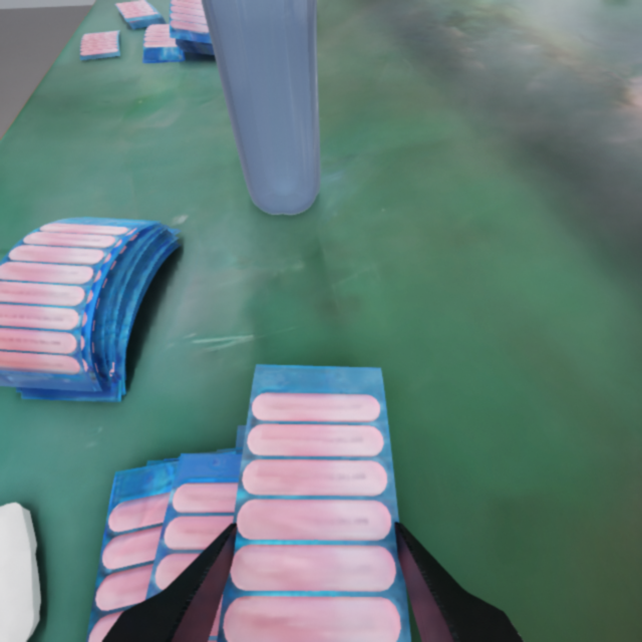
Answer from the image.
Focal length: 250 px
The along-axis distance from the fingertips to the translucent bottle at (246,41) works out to 0.027 metres.
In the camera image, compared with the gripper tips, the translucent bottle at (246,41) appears higher.
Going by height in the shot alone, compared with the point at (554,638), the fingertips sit higher.
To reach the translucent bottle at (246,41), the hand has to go left.
